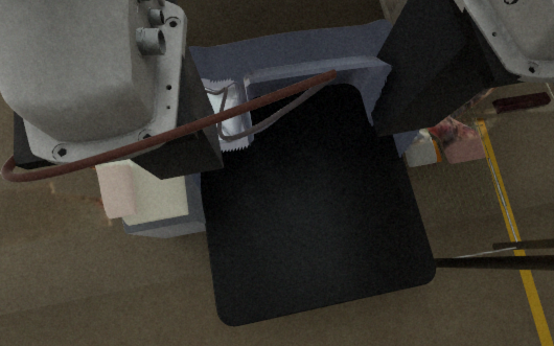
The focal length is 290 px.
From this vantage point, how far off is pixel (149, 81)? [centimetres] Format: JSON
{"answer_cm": 28.9}
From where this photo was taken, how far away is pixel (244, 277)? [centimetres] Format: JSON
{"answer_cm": 79.8}
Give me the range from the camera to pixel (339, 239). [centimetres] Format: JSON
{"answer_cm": 82.9}
